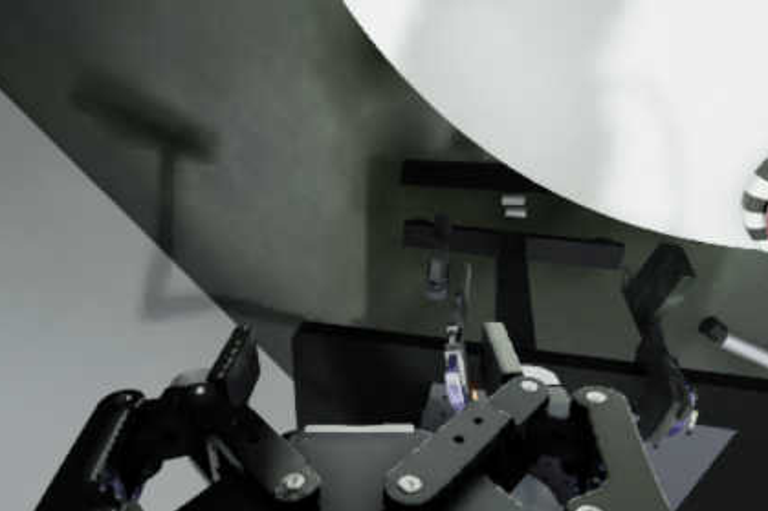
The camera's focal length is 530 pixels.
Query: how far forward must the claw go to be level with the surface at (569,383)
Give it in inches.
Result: 10.3
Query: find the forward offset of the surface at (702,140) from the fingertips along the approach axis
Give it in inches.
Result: 9.0
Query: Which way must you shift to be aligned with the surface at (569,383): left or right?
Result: right
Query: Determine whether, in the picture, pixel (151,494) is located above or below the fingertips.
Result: below
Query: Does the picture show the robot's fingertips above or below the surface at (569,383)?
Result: above
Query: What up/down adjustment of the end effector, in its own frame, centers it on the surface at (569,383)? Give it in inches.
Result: down: 7.9
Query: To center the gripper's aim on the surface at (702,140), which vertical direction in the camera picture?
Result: up
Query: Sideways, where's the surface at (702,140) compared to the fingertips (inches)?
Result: right: 9.8
